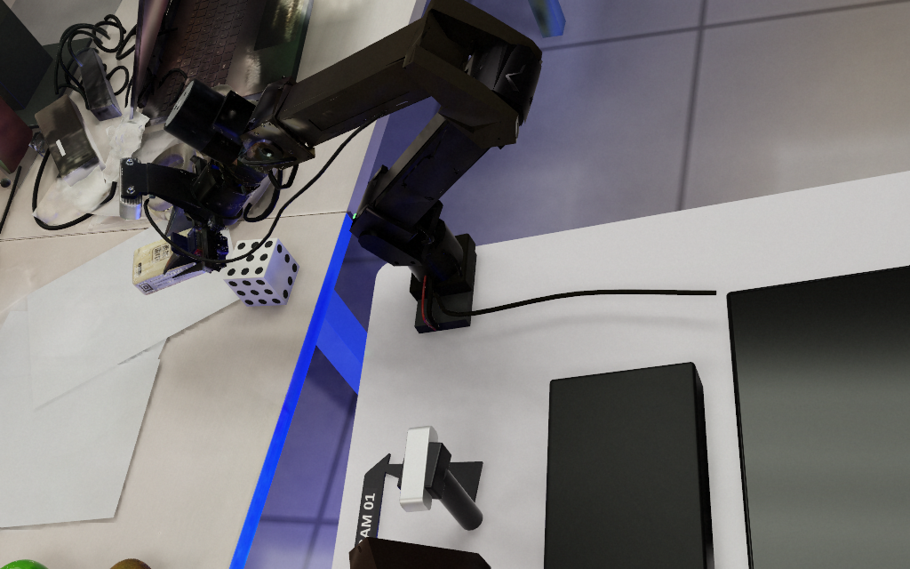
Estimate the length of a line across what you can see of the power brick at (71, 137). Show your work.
Actual size: about 6.4 cm
Endpoints: (48, 149), (88, 130)
Apparent size = sqrt((88 - 48)^2 + (149 - 130)^2) = 44 px
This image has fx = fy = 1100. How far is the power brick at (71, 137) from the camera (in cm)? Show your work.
Distance from the camera = focal length * actual size / apparent size = 1100 * 6.4 / 44 = 160.0 cm
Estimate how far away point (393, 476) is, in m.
1.117
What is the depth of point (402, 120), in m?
2.613
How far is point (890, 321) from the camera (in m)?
0.992
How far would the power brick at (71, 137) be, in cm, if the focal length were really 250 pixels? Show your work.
Distance from the camera = focal length * actual size / apparent size = 250 * 6.4 / 44 = 36.4 cm
